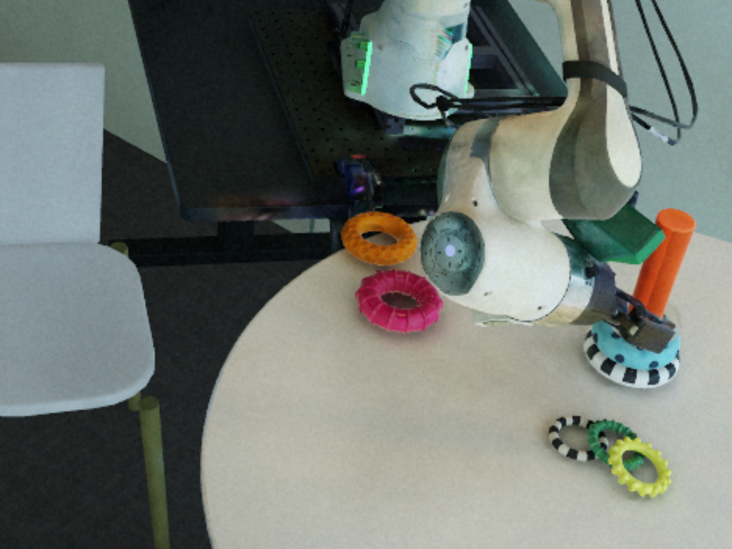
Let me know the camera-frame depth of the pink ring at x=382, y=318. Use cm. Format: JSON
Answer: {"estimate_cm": 146}
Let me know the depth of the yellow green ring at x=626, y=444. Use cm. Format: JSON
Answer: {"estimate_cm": 135}
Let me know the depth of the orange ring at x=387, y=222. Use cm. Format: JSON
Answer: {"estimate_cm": 160}
